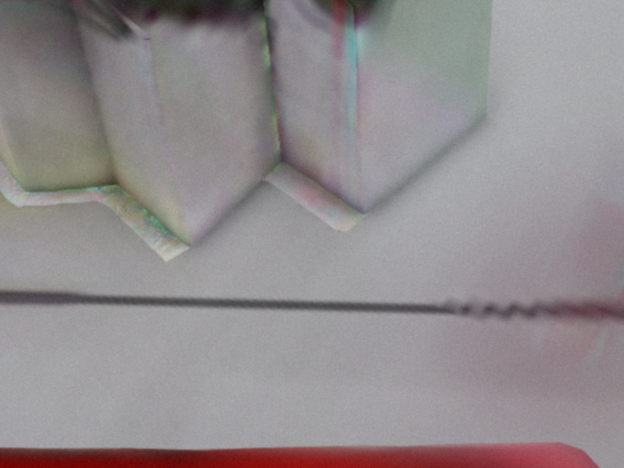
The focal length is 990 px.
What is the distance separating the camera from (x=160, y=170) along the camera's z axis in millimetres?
336

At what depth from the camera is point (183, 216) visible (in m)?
0.34

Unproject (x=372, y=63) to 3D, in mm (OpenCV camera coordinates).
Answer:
(20, -55, 320)

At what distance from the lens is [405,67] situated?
0.34 meters

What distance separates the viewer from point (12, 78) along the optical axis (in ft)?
1.14

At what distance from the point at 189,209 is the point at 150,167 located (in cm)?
2.0

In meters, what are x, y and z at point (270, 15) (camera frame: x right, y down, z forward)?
(-0.014, -0.076, 0.340)

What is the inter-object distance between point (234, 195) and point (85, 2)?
8.8cm

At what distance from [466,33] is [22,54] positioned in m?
0.16

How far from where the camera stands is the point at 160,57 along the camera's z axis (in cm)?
30.2

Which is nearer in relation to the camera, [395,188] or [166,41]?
[166,41]

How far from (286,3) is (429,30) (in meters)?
0.05

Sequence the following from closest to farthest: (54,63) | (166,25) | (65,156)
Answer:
(166,25) → (54,63) → (65,156)

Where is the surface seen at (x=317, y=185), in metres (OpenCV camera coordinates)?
(0.002, -0.018, 0.371)

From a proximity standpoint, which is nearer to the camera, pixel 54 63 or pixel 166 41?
pixel 166 41

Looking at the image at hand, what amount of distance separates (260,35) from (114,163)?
0.251 feet

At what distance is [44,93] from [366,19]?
0.401 ft

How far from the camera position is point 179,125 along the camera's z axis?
0.32 meters

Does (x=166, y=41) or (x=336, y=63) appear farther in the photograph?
(x=336, y=63)

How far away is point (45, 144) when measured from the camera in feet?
1.20

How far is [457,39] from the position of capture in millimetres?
355

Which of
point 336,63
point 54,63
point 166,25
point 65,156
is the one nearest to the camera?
point 166,25

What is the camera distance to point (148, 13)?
0.29 metres
